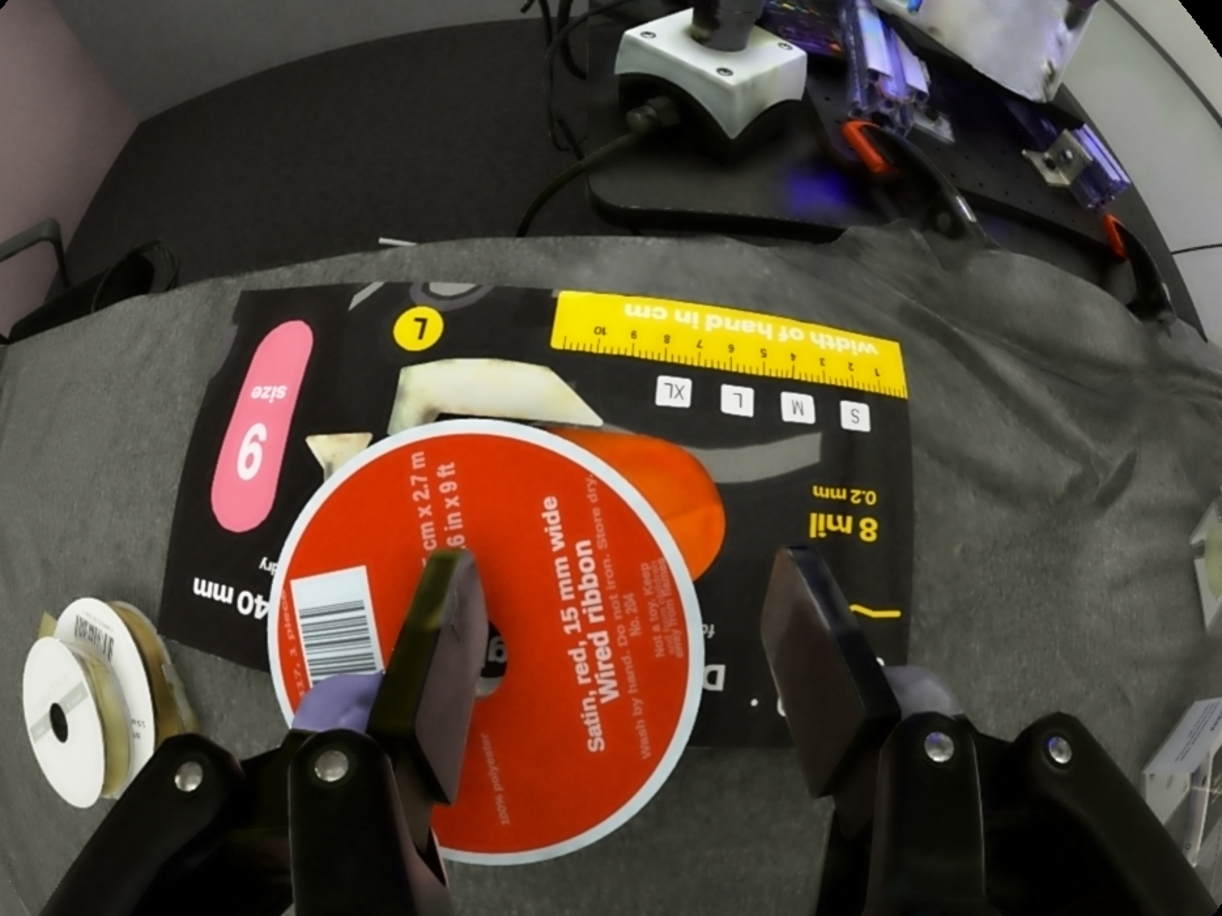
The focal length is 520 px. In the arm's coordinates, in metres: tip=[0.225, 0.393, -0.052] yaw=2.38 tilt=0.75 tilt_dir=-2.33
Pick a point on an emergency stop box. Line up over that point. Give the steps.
Emergency stop box: at (736, 65)
Where the gripper would land: (623, 582)
Error right in the picture ≈ 0.062 m
Error up in the picture ≈ 0.235 m
Picture right, in the arm's axes = (cos(yaw), sin(yaw)) = (cos(2.38), sin(2.38)) = (-0.724, 0.690)
Picture up, in the arm's axes = (-sin(yaw), cos(yaw)) = (-0.690, -0.724)
Move = error right × picture right + error up × picture up = 0.062 × (-0.724, 0.690) + 0.235 × (-0.690, -0.724) = (-0.207, -0.127) m
Goal = tip + move = (0.225, 0.393) + (-0.207, -0.127) = (0.018, 0.266) m
Distance to move = √((-0.207)² + (-0.127)²) = 0.243 m
Lined up to begin with (within 0.02 m)? 0.243 ≥ 0.02, so no
